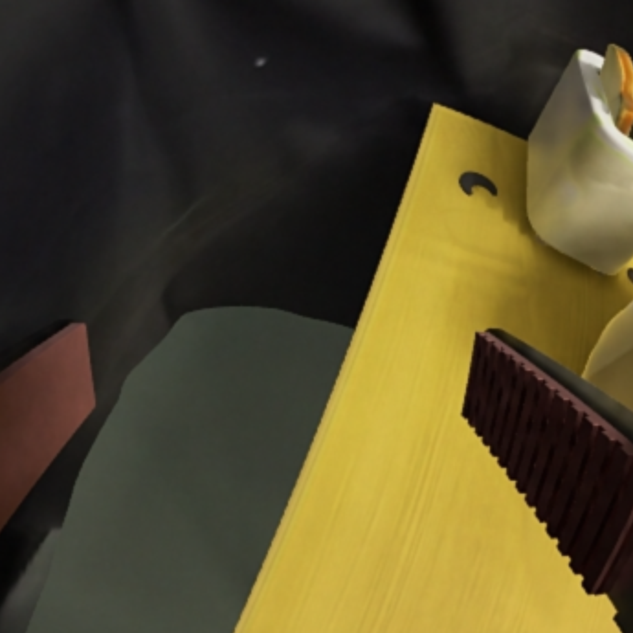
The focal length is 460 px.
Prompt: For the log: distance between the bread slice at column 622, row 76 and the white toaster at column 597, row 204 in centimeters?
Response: The 3D distance between the bread slice at column 622, row 76 and the white toaster at column 597, row 204 comes to 12.9 cm.

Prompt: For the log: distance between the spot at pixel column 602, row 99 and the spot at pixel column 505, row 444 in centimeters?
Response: The 3D distance between the spot at pixel column 602, row 99 and the spot at pixel column 505, row 444 comes to 44.3 cm.

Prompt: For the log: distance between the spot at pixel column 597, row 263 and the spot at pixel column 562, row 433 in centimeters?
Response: The 3D distance between the spot at pixel column 597, row 263 and the spot at pixel column 562, row 433 comes to 46.8 cm.

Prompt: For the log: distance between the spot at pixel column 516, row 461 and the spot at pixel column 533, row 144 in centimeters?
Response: The 3D distance between the spot at pixel column 516, row 461 and the spot at pixel column 533, row 144 comes to 55.8 cm.

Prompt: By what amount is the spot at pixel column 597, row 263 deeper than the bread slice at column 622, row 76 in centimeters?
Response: The spot at pixel column 597, row 263 is more remote from the camera than the bread slice at column 622, row 76 by 11.3 cm.

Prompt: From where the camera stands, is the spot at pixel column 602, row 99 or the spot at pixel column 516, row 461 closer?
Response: Of the spot at pixel column 602, row 99 and the spot at pixel column 516, row 461, the shallower in depth is the spot at pixel column 516, row 461.

